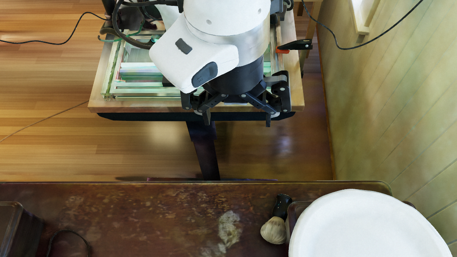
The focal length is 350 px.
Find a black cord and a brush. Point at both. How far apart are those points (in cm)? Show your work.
Black cord: at (86, 243), depth ≈ 75.4 cm
Brush: at (278, 228), depth ≈ 71.3 cm
Offset in the image plane ≈ 41.2 cm
Depth offset = 75.4 - 71.3 = 4.1 cm
Straight-line distance = sqrt(offset in the image plane^2 + depth offset^2) = sqrt(41.2^2 + 4.1^2) = 41.4 cm
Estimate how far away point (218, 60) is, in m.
0.34
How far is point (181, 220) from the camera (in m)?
0.78
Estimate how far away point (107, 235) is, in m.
0.76
